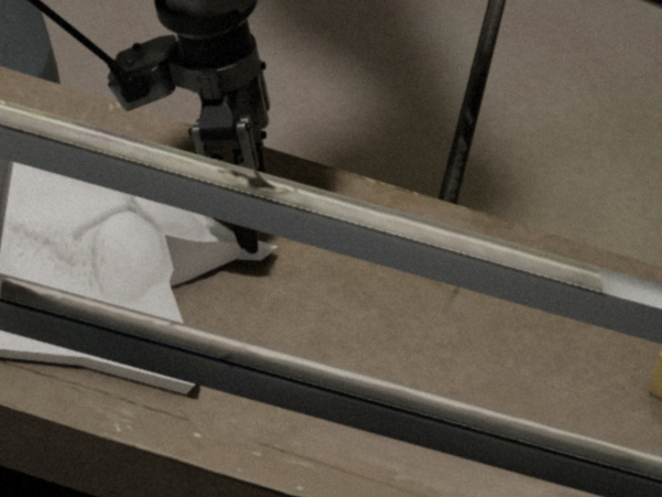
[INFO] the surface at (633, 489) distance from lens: 251 centimeters.
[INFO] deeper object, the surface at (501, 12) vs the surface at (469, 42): The surface at (469, 42).
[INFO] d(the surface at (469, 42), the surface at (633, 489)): 170 centimeters.
